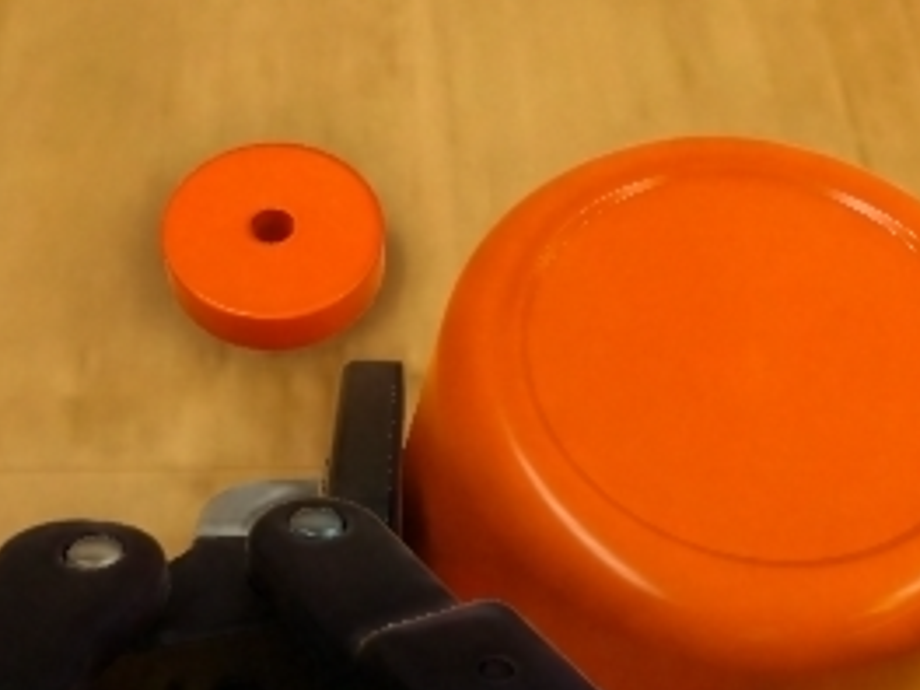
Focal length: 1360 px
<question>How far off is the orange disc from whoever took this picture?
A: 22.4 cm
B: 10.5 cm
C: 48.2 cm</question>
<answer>A: 22.4 cm</answer>
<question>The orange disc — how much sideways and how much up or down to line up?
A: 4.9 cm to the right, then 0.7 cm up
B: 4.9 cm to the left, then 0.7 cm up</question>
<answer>B: 4.9 cm to the left, then 0.7 cm up</answer>
